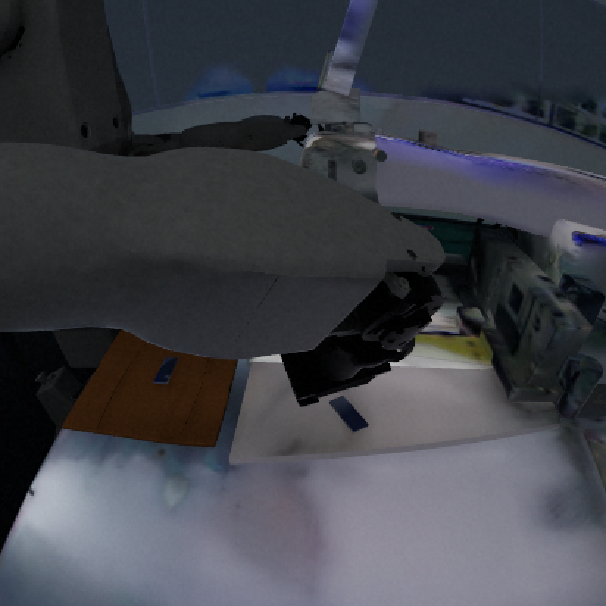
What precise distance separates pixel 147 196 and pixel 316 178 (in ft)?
0.307

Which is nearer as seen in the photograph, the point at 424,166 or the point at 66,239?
the point at 66,239

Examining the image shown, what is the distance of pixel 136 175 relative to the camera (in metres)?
0.150

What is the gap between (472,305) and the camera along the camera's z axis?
0.634 meters

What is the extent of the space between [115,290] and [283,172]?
104 millimetres

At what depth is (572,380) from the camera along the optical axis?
0.395 metres

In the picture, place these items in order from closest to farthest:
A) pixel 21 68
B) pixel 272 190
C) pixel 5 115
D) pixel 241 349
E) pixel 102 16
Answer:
pixel 272 190, pixel 241 349, pixel 21 68, pixel 5 115, pixel 102 16

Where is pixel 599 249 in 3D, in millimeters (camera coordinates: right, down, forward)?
(475, -110, 457)

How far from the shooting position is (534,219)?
1.665 feet

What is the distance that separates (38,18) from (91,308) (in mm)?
576

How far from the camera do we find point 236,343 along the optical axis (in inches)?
7.71

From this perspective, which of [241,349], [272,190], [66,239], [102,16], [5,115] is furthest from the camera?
[102,16]

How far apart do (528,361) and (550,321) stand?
7.6cm

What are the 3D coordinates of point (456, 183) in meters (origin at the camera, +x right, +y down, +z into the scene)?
(0.226, -0.182, 0.494)

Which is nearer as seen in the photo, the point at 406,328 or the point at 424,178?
the point at 406,328

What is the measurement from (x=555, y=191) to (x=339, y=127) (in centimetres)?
35.9

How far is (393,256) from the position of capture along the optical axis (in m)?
0.188

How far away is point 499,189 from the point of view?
49.0cm

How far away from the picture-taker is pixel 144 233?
138mm

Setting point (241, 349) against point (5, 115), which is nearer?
point (241, 349)

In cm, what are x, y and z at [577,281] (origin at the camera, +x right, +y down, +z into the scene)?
(42.2, -5.3, 46.0)

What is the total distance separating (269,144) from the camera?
95.1cm
